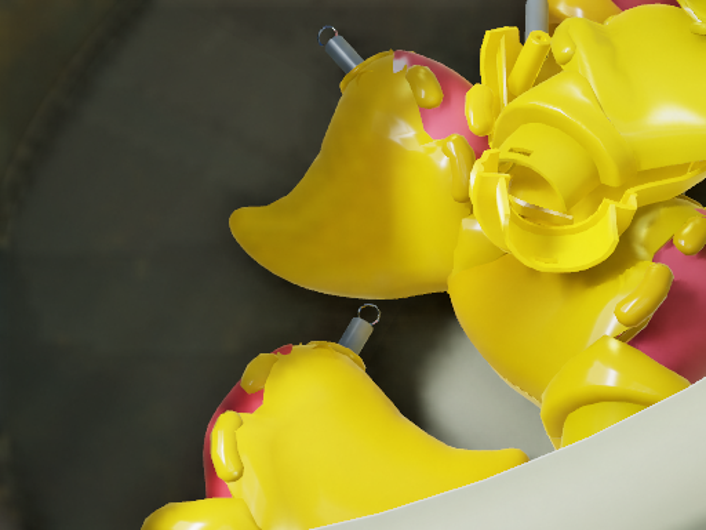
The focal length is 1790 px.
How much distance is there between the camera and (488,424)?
1.237 feet

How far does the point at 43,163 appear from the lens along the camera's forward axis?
0.459 m

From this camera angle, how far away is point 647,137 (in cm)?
35.5

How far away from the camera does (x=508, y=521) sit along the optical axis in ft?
0.679

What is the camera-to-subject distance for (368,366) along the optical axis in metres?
0.394

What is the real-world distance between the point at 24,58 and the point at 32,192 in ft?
0.115

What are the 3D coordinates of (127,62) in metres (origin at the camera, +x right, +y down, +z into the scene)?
(-0.059, -0.053, 0.470)

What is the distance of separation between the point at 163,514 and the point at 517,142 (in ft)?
0.331

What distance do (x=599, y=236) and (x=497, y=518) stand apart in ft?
0.467

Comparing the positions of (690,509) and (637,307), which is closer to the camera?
(690,509)

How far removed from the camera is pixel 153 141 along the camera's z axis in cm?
45.1

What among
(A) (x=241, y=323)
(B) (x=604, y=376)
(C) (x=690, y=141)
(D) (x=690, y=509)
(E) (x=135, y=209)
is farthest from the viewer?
(E) (x=135, y=209)

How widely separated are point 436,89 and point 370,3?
87 millimetres

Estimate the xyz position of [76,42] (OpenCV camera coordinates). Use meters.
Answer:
(-0.073, -0.059, 0.471)

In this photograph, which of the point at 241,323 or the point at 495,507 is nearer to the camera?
the point at 495,507

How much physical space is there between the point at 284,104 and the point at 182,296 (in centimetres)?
5.8

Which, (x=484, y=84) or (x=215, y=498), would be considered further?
(x=484, y=84)

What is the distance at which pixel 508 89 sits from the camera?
1.257 feet

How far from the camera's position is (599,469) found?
207mm

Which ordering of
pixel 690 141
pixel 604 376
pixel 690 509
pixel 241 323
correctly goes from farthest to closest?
1. pixel 241 323
2. pixel 690 141
3. pixel 604 376
4. pixel 690 509

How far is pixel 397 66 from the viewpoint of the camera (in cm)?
38.3

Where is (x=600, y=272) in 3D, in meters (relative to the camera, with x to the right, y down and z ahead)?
(0.048, 0.001, 0.345)

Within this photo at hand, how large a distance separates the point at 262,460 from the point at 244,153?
11.8 cm
